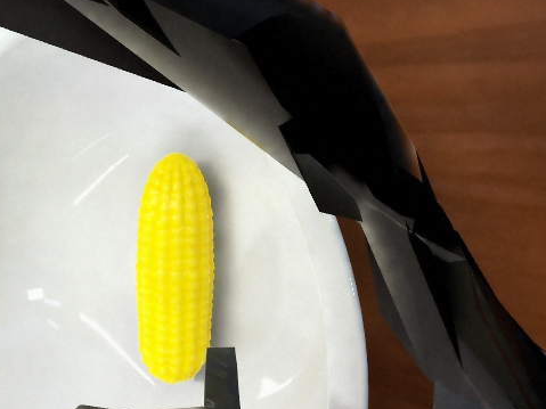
Give the depth of pixel [2, 327] relative to the camera.
A. 28.3 centimetres
B. 47.9 centimetres
C. 16.7 centimetres
-> A
Give the depth of the yellow toy corn at [174, 328] relative to the camera.
A. 24.4 centimetres
B. 47.8 centimetres
-> A
Give the depth of pixel [37, 374] relative to the camera.
A. 28.4 centimetres
B. 18.7 centimetres
-> A
Give the depth of pixel [78, 283] relative to the camera.
A. 55.3 centimetres
B. 29.7 centimetres
-> B
Give the depth of pixel [520, 223] relative to the camera.
A. 20.0 centimetres
B. 7.7 centimetres
C. 12.4 centimetres
D. 4.7 centimetres
-> A
Give the depth of pixel [543, 342] relative to the camera.
A. 20.1 centimetres
B. 38.0 centimetres
-> A
